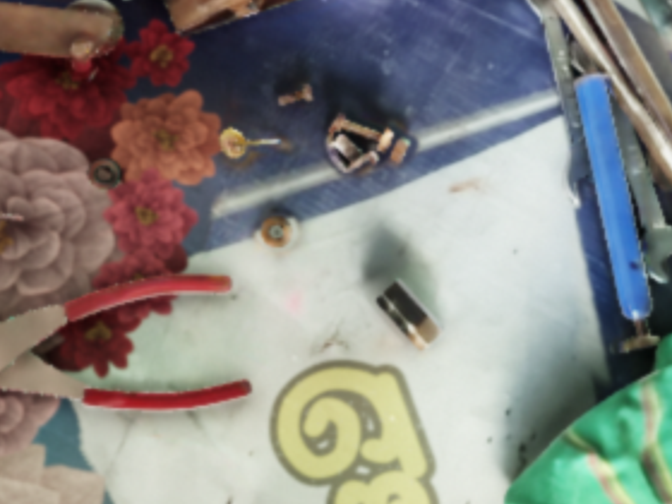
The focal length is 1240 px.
In camera coordinates, the flat rusty strap near (94,20) has a depth of 21.8 inches.
Along the camera's viewing axis, the point at (109,1) is 22.8 inches out.
A string stretched from the slim grey spanner near (560,61) to the flat rusty strap near (94,20) would measure 8.8 inches.
